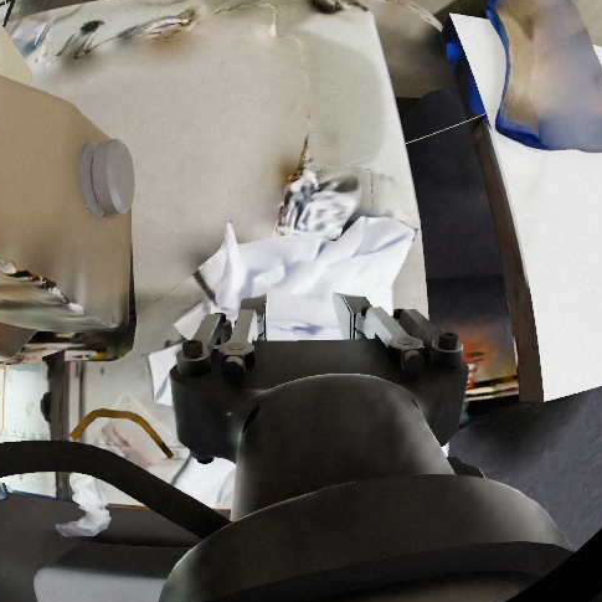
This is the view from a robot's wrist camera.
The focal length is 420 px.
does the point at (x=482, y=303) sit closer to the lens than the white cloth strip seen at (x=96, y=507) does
No.
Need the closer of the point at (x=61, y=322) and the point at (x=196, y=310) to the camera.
The point at (x=61, y=322) is closer to the camera.
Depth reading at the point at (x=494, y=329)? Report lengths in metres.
Estimated at 1.050 metres.
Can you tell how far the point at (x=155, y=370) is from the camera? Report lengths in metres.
Roughly 0.302 metres from the viewpoint.
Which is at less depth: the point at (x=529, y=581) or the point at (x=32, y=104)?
The point at (x=529, y=581) is nearer.
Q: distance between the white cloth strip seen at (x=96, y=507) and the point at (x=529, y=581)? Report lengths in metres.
Around 0.327 metres, point to point.
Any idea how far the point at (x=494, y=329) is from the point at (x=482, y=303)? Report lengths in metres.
0.078 metres
